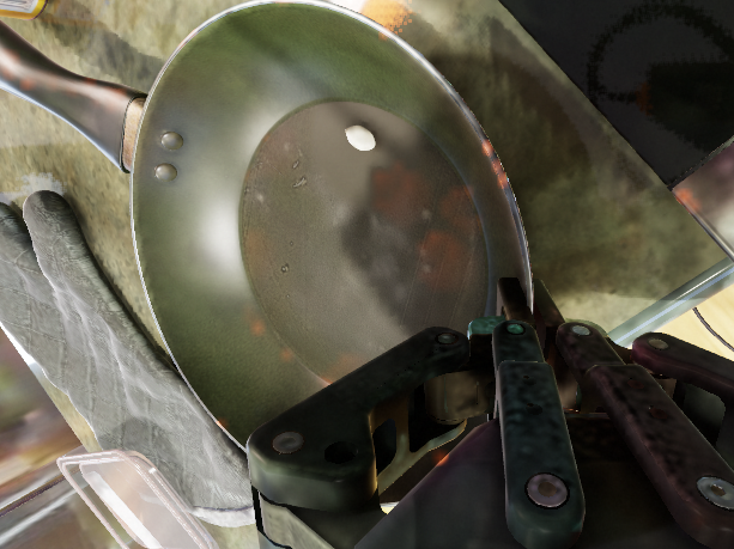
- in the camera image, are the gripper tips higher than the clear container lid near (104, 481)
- Yes.
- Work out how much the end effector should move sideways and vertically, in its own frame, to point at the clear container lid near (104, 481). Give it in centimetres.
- Go 31.4 cm left and 24.4 cm down.
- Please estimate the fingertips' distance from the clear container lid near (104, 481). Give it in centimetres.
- That's about 43.1 cm.
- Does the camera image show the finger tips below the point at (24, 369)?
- No.
